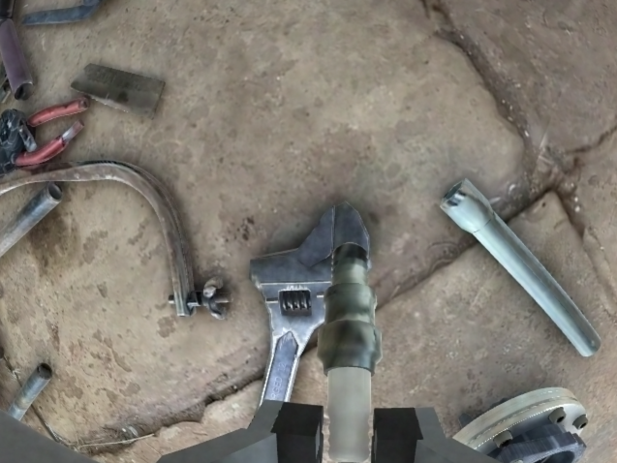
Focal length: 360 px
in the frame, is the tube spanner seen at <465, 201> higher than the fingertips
Yep.
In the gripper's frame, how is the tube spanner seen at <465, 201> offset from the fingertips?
7.1 centimetres right, then 6.7 centimetres up, then 14.2 centimetres forward.
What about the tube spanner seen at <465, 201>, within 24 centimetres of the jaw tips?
Yep.
